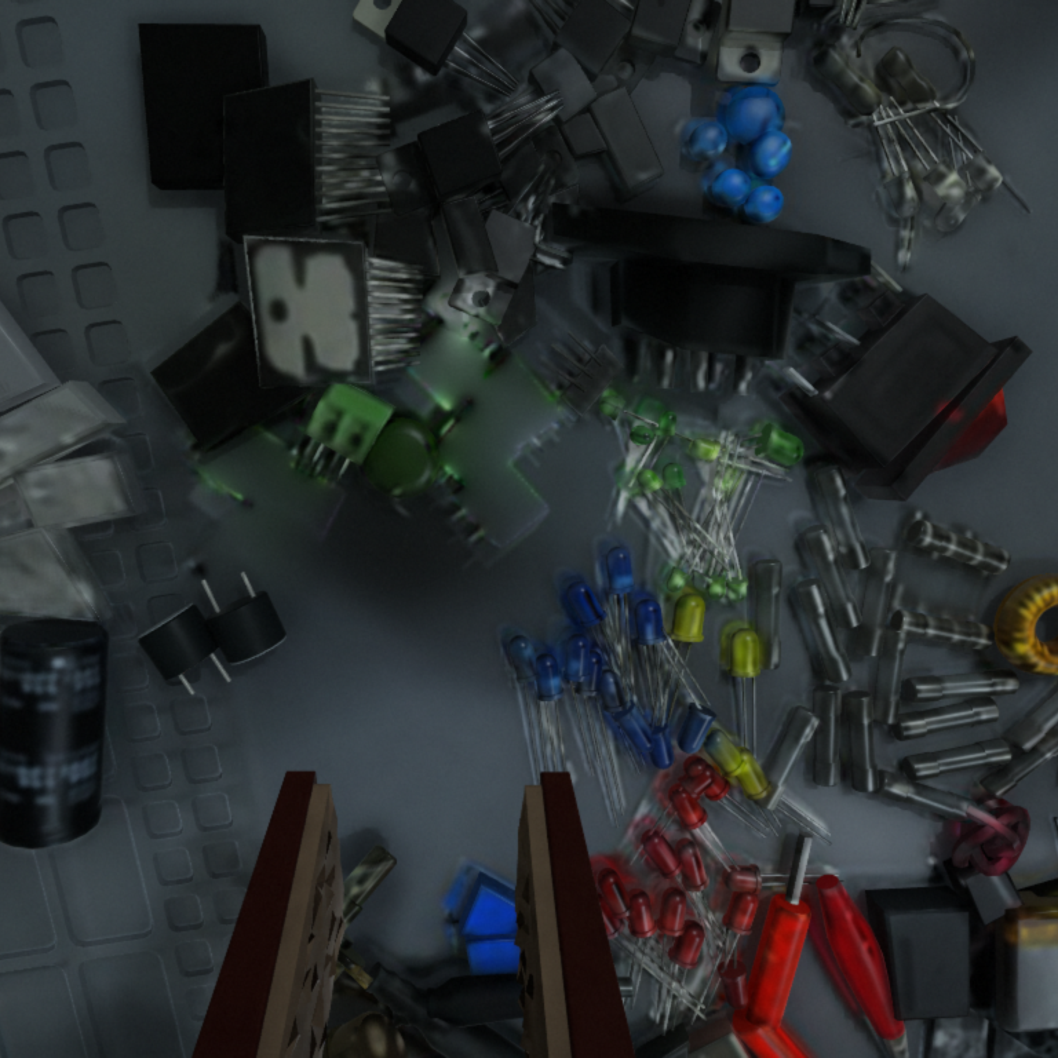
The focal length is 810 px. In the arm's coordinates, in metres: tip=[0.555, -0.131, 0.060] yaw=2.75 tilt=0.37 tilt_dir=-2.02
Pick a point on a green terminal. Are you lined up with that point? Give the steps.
Green terminal: pixel (336, 416)
Spot straight below the gripper: (435, 687)
Gap right in the picture ≈ -0.018 m
Gap up in the picture ≈ 0.053 m
Picture right, in the arm's axes = (cos(yaw), sin(yaw)) = (cos(2.75), sin(2.75)) = (-0.924, 0.382)
Picture up, in the arm's axes = (-sin(yaw), cos(yaw)) = (-0.382, -0.924)
Move = gap right × picture right + gap up × picture up = -0.018 × (-0.924, 0.382) + 0.053 × (-0.382, -0.924) = (-0.004, -0.056) m
Goal = tip + move = (0.555, -0.131) + (-0.004, -0.056) = (0.551, -0.187) m
Distance to move = √((-0.004)² + (-0.056)²) = 0.056 m
Lined up (within 0.02 m)? 0.056 ≥ 0.02, so no
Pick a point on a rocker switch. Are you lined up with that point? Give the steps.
Rocker switch: pixel (914, 408)
Spot straight below the gripper: (435, 687)
Gap right in the picture ≈ 0.083 m
Gap up in the picture ≈ 0.055 m
Picture right, in the arm's axes = (cos(yaw), sin(yaw)) = (cos(2.75), sin(2.75)) = (-0.924, 0.382)
Picture up, in the arm's axes = (-sin(yaw), cos(yaw)) = (-0.382, -0.924)
Move = gap right × picture right + gap up × picture up = 0.083 × (-0.924, 0.382) + 0.055 × (-0.382, -0.924) = (-0.098, -0.019) m
Goal = tip + move = (0.555, -0.131) + (-0.098, -0.019) = (0.457, -0.150) m
Distance to move = √((-0.098)² + (-0.019)²) = 0.100 m
Lined up (within 0.02 m)? 0.100 ≥ 0.02, so no
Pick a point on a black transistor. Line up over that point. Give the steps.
Black transistor: pixel (467, 148)
Spot straight below the gripper: (435, 687)
Gap right in the picture ≈ 0.006 m
Gap up in the picture ≈ 0.098 m
Picture right, in the arm's axes = (cos(yaw), sin(yaw)) = (cos(2.75), sin(2.75)) = (-0.924, 0.382)
Picture up, in the arm's axes = (-sin(yaw), cos(yaw)) = (-0.382, -0.924)
Move = gap right × picture right + gap up × picture up = 0.006 × (-0.924, 0.382) + 0.098 × (-0.382, -0.924) = (-0.043, -0.088) m
Goal = tip + move = (0.555, -0.131) + (-0.043, -0.088) = (0.512, -0.219) m
Distance to move = √((-0.043)² + (-0.088)²) = 0.098 m
Already lined up (within 0.02 m)? 0.098 ≥ 0.02, so no
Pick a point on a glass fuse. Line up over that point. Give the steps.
Glass fuse: pixel (843, 510)
Spot straight below the gripper: (435, 687)
Gap right in the picture ≈ 0.076 m
Gap up in the picture ≈ 0.036 m
Picture right, in the arm's axes = (cos(yaw), sin(yaw)) = (cos(2.75), sin(2.75)) = (-0.924, 0.382)
Picture up, in the arm's axes = (-sin(yaw), cos(yaw)) = (-0.382, -0.924)
Move = gap right × picture right + gap up × picture up = 0.076 × (-0.924, 0.382) + 0.036 × (-0.382, -0.924) = (-0.084, -0.004) m
Goal = tip + move = (0.555, -0.131) + (-0.084, -0.004) = (0.471, -0.135) m
Distance to move = √((-0.084)² + (-0.004)²) = 0.084 m
Already lined up (within 0.02 m)? 0.084 ≥ 0.02, so no
